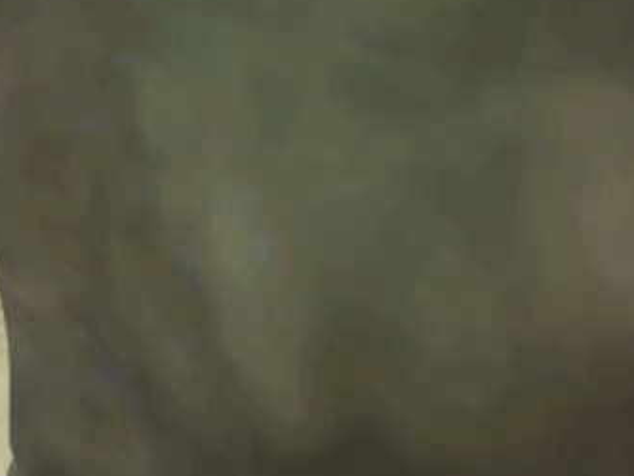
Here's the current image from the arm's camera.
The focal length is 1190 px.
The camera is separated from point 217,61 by 100 mm.
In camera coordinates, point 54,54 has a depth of 109 mm.
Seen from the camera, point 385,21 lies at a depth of 93 mm.
